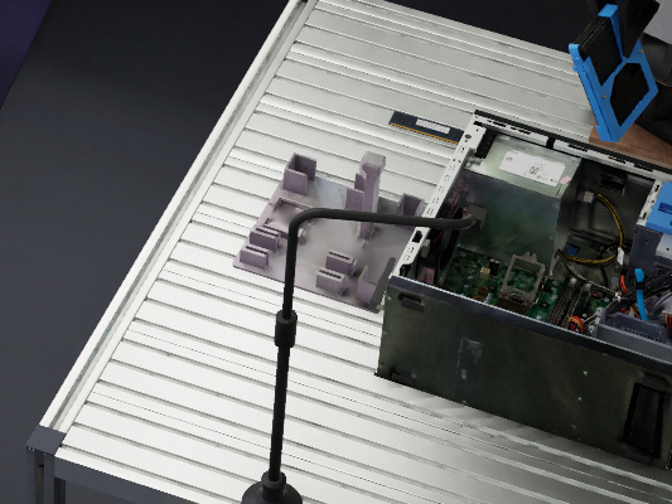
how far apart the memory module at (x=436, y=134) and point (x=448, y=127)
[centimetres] roughly 2 centimeters
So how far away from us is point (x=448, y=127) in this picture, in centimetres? roughly 454 centimeters
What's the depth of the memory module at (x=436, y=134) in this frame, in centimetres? roughly 454 centimeters
